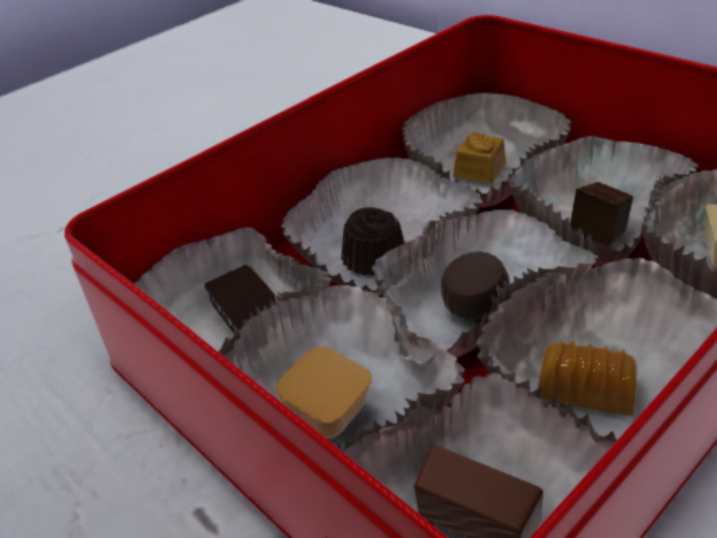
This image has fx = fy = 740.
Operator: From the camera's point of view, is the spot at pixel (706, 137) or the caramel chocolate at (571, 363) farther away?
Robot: The spot at pixel (706, 137)
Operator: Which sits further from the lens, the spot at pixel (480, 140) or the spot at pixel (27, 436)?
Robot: The spot at pixel (480, 140)
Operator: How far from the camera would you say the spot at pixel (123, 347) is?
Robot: 26.7 cm
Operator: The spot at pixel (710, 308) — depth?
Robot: 26.6 cm
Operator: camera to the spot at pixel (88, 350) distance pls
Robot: 30.6 cm
